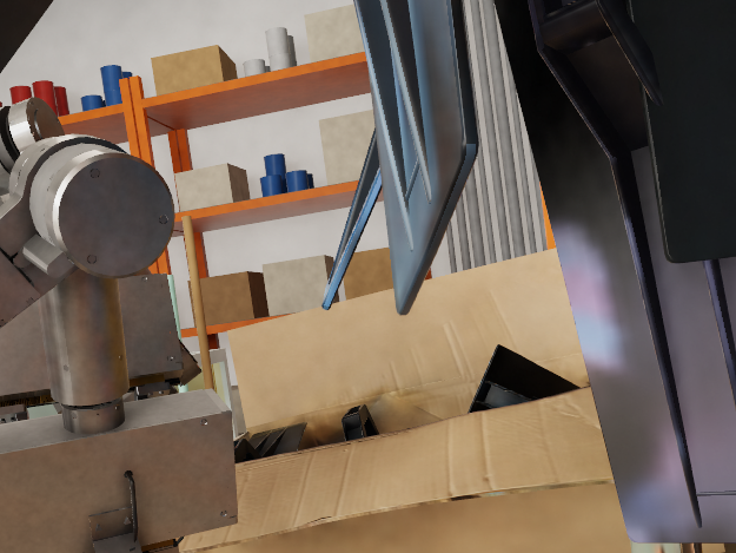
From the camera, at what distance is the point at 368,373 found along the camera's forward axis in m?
1.309

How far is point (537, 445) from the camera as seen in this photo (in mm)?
848

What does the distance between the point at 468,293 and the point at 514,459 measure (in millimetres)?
493

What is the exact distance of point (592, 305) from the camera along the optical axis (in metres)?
0.379

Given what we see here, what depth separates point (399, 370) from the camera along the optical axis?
1.302m

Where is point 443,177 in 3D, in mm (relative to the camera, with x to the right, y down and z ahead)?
(15, -20, 185)

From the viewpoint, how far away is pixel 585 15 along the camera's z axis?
0.311 metres

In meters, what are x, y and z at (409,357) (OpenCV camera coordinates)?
(0.061, 0.126, 1.304)

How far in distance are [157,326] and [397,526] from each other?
1.368 feet

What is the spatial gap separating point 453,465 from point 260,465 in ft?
0.807

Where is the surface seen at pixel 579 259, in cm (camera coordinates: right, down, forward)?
(9.1, -0.6, 38.2)

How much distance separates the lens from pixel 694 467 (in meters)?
0.356

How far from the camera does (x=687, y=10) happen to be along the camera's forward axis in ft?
1.092

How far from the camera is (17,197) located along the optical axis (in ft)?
1.414

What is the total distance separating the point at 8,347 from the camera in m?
0.645
